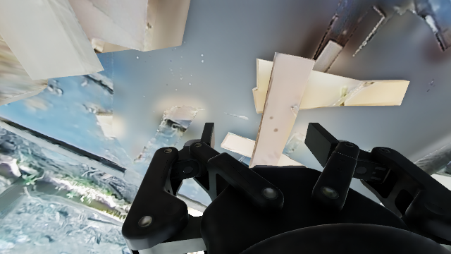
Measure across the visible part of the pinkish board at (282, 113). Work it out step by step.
True size ≈ 6.9 cm
Edge pixels: (262, 109), (296, 117)
Apparent size = √((296 − 262)² + (117 − 109)²) = 35 px
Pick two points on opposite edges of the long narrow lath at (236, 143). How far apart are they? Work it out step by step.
True size ≈ 7.1 cm
Edge pixels: (224, 139), (253, 149)
Apparent size = √((253 − 224)² + (149 − 139)²) = 31 px
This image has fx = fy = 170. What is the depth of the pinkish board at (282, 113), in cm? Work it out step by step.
Distance = focal length × true size / apparent size = 170 × 6.9 / 35 = 33.5 cm
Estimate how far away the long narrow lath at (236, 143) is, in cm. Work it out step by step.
Distance = focal length × true size / apparent size = 170 × 7.1 / 31 = 38.9 cm
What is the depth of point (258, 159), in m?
0.39
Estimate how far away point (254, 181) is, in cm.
7.8
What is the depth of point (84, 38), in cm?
14.8
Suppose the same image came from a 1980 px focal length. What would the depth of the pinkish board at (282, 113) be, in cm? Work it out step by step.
Distance = focal length × true size / apparent size = 1980 × 6.9 / 35 = 390.3 cm
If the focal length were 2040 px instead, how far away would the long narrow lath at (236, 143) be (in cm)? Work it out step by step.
Distance = focal length × true size / apparent size = 2040 × 7.1 / 31 = 467.2 cm
